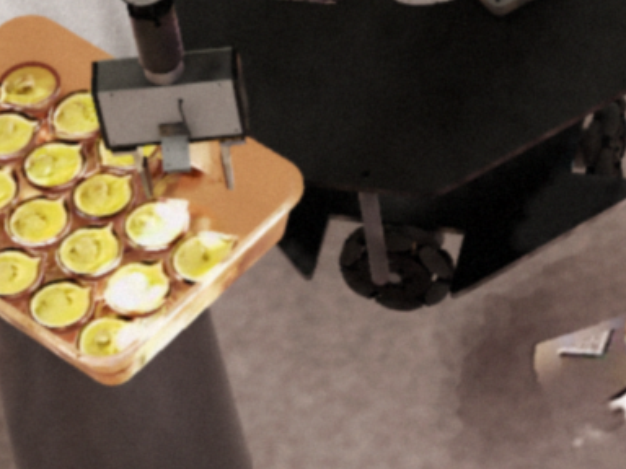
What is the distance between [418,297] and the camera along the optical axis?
3732mm

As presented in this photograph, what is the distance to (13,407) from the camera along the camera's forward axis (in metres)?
3.417

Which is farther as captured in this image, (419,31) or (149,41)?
(419,31)

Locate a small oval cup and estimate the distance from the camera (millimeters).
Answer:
(144,227), 3251 millimeters

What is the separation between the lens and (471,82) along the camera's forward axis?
11.631 ft

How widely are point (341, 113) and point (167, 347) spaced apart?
0.382 metres

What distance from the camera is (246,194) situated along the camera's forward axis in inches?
129.84

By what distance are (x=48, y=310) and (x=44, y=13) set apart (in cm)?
64.7

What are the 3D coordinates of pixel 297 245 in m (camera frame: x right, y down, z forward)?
(-0.018, 0.012, 3.668)

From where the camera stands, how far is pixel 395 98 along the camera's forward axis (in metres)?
3.543

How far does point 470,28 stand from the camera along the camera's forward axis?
359.7 centimetres

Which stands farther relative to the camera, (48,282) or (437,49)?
(437,49)

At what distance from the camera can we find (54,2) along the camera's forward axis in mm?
3751

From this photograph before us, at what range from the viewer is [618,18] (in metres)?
3.581

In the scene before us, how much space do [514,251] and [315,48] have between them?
1.073ft

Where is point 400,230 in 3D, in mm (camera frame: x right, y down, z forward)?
(101, -5, 3649)

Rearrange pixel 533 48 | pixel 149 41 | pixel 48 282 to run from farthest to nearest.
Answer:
pixel 533 48 > pixel 48 282 > pixel 149 41

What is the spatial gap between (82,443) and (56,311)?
0.794 ft
